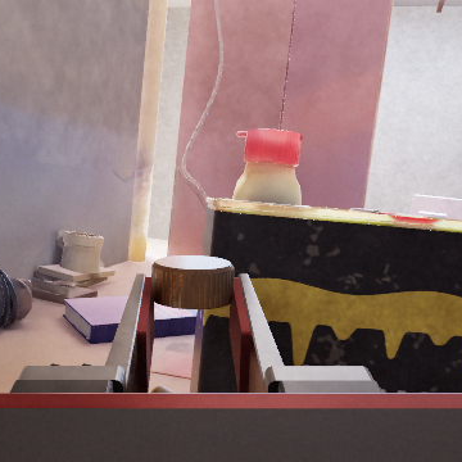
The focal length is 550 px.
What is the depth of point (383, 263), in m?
0.277
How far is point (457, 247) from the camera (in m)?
0.277
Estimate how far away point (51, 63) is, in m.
1.010
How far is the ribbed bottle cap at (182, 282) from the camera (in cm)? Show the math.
Real size: about 2.9 cm
Endpoints: (151, 282), (233, 282)
Apparent size = 233 - 151 = 82 px
Depth = focal length * real size / apparent size = 550 * 2.9 / 82 = 19.5 cm
